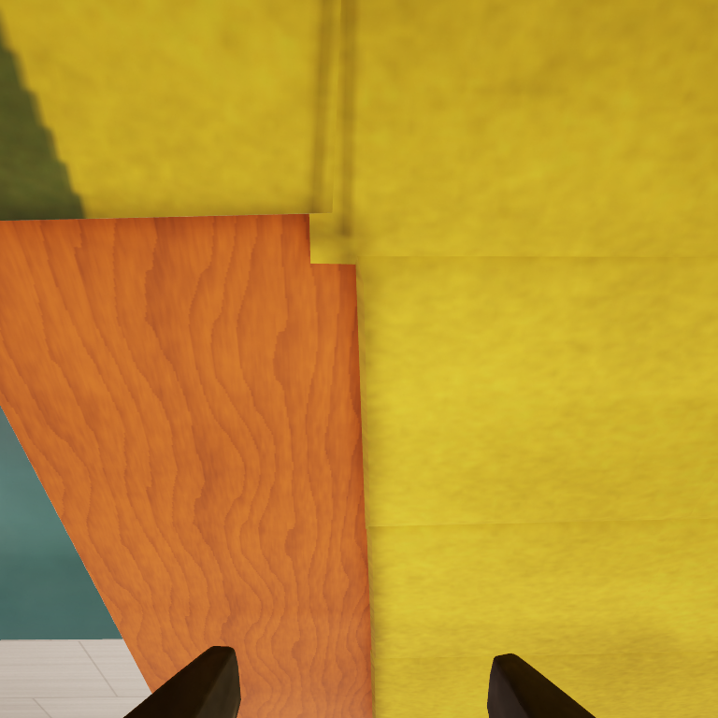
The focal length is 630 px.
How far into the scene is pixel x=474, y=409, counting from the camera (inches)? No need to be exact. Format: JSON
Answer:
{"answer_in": 5}
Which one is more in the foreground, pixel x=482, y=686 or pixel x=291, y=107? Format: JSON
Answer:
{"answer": "pixel x=291, y=107"}
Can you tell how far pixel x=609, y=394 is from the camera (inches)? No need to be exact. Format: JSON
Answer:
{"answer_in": 5}
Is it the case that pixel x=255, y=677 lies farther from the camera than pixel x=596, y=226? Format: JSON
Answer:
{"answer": true}
